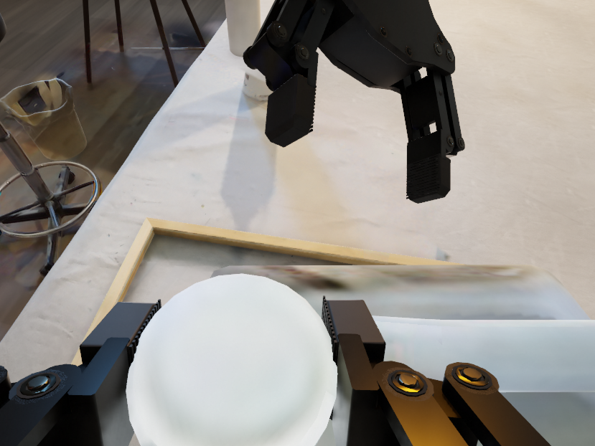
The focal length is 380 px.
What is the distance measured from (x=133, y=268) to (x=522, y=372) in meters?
0.35

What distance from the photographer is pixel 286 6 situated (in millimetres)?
132

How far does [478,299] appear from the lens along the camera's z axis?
0.495 feet

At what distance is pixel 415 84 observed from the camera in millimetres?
190

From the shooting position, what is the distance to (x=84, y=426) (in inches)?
2.06

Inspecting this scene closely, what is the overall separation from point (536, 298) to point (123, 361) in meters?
0.15

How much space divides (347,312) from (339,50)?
0.13m

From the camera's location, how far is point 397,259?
0.39 metres

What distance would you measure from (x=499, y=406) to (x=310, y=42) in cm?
12.4

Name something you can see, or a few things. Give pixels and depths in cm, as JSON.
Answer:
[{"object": "bin", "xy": [57, 122], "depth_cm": 163.7}]

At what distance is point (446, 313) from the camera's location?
14.6cm

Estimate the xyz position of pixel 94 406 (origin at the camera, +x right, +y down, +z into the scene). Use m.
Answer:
(-0.029, 0.026, 0.052)

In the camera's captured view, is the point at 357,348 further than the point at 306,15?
No

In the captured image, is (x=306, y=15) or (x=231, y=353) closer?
(x=231, y=353)

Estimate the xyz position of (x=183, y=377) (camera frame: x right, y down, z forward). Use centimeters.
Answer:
(-1.9, 2.6, 6.2)

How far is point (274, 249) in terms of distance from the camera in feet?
1.35

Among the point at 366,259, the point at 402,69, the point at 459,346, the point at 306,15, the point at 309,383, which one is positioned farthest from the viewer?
the point at 366,259

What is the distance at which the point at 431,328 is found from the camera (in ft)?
0.39
